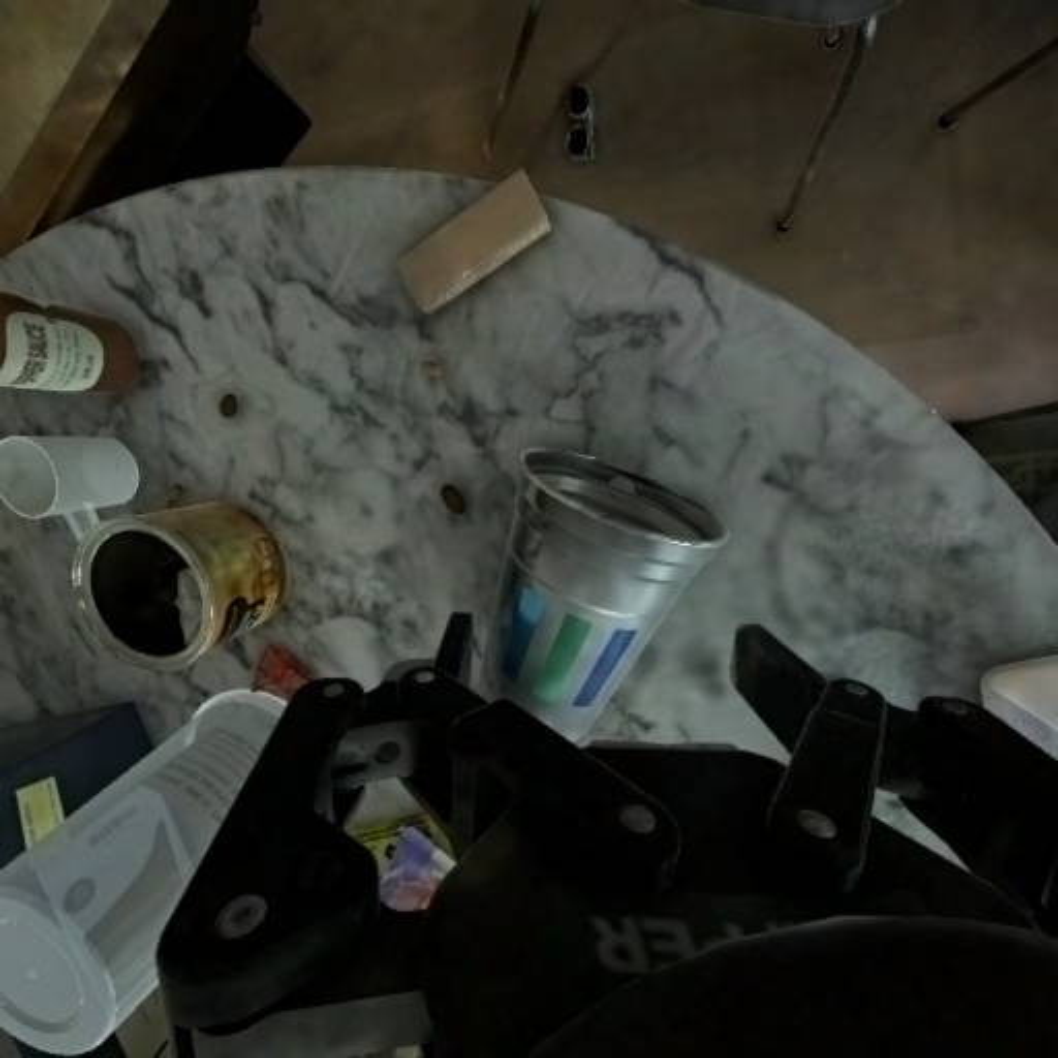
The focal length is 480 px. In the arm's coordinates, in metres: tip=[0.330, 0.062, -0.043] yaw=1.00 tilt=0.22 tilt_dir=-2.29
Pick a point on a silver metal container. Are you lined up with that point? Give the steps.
Silver metal container: pixel (571, 625)
Spot straight below the gripper: (599, 609)
Error right in the image ≈ -0.010 m
Error up in the image ≈ -0.008 m
Image right, in the arm's axes = (cos(yaw), sin(yaw)) = (cos(1.00), sin(1.00)) = (0.540, 0.841)
Image up, in the arm's axes = (-sin(yaw), cos(yaw)) = (-0.841, 0.540)
Move = error right × image right + error up × image up = -0.010 × (0.540, 0.841) + (-0.008) × (-0.841, 0.540) = (0.001, -0.013) m
Target = tip + move = (0.330, 0.062) + (0.001, -0.013) = (0.331, 0.049) m
Distance to move = √(0.001² + (-0.013)²) = 0.013 m
Lined up (within 0.02 m)? 0.013 < 0.02, so yes
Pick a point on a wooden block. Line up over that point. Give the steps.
Wooden block: pixel (517, 222)
Spot straight below the gripper: (599, 609)
Error right in the image ≈ -0.054 m
Error up in the image ≈ 0.163 m
Image right, in the arm's axes = (cos(yaw), sin(yaw)) = (cos(1.00), sin(1.00)) = (0.540, 0.841)
Image up, in the arm's axes = (-sin(yaw), cos(yaw)) = (-0.841, 0.540)
Move = error right × image right + error up × image up = -0.054 × (0.540, 0.841) + 0.163 × (-0.841, 0.540) = (-0.166, 0.043) m
Target = tip + move = (0.330, 0.062) + (-0.166, 0.043) = (0.164, 0.105) m
Distance to move = √((-0.166)² + 0.043²) = 0.171 m
Lined up already (within 0.02 m)? 0.171 ≥ 0.02, so no
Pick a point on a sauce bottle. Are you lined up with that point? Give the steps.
Sauce bottle: pixel (46, 339)
Spot straight below the gripper: (599, 609)
Error right in the image ≈ -0.288 m
Error up in the image ≈ 0.100 m
Image right, in the arm's axes = (cos(yaw), sin(yaw)) = (cos(1.00), sin(1.00)) = (0.540, 0.841)
Image up, in the arm's axes = (-sin(yaw), cos(yaw)) = (-0.841, 0.540)
Move = error right × image right + error up × image up = -0.288 × (0.540, 0.841) + 0.100 × (-0.841, 0.540) = (-0.240, -0.188) m
Target = tip + move = (0.330, 0.062) + (-0.240, -0.188) = (0.090, -0.126) m
Distance to move = √((-0.240)² + (-0.188)²) = 0.305 m
Lined up (within 0.02 m)? 0.305 ≥ 0.02, so no
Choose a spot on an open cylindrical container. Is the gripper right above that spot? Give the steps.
Open cylindrical container: pixel (226, 579)
Spot straight below the gripper: (599, 609)
Error right in the image ≈ -0.197 m
Error up in the image ≈ -0.019 m (measured parallel to the ground, though from here the point appears above the landing spot)
Image right, in the arm's axes = (cos(yaw), sin(yaw)) = (cos(1.00), sin(1.00)) = (0.540, 0.841)
Image up, in the arm's axes = (-sin(yaw), cos(yaw)) = (-0.841, 0.540)
Move = error right × image right + error up × image up = -0.197 × (0.540, 0.841) + (-0.019) × (-0.841, 0.540) = (-0.090, -0.176) m
Target = tip + move = (0.330, 0.062) + (-0.090, -0.176) = (0.240, -0.114) m
Distance to move = √((-0.090)² + (-0.176)²) = 0.198 m
Lined up (within 0.02 m)? 0.198 ≥ 0.02, so no
